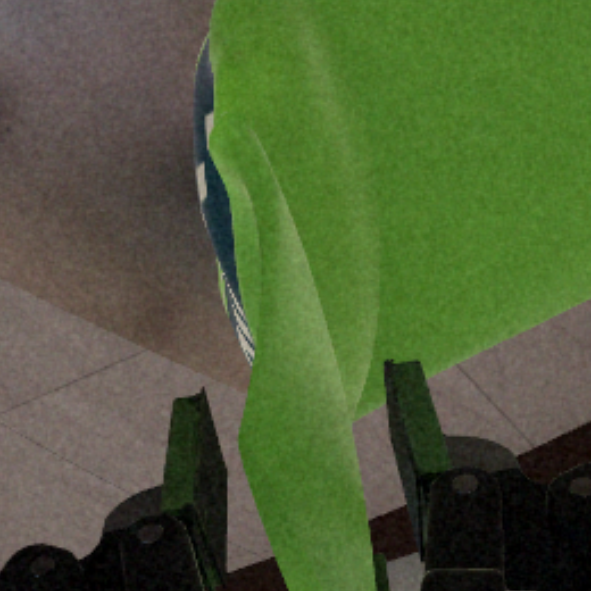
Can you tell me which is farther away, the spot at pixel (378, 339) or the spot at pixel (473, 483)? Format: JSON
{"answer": "spot at pixel (378, 339)"}
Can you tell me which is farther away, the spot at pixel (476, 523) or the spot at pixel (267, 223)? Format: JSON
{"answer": "spot at pixel (267, 223)"}
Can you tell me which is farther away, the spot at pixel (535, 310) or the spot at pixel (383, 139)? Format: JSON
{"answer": "spot at pixel (535, 310)"}
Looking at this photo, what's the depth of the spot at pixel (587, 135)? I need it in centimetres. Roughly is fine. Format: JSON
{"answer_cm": 28}
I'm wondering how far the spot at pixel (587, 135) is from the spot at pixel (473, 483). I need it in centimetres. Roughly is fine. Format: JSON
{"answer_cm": 21}
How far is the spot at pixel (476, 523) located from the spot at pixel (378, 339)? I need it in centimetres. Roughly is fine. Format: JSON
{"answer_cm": 18}
